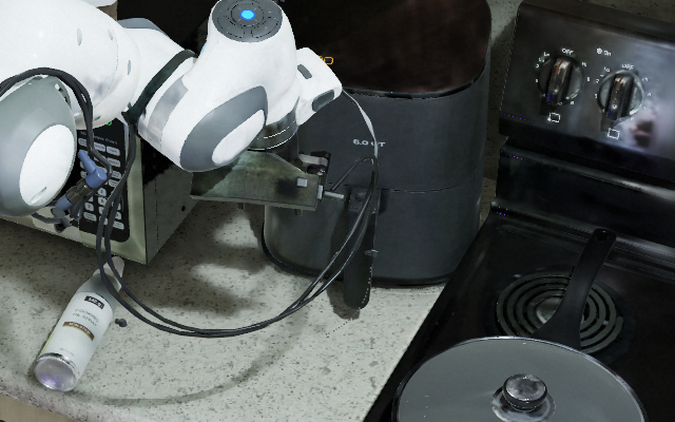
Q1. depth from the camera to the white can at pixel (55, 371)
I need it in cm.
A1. 220

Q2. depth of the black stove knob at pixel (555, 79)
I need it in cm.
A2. 222

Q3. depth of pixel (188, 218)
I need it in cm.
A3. 247

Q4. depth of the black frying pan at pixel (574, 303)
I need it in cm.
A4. 216

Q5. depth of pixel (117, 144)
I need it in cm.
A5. 225

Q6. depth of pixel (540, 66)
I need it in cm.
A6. 226

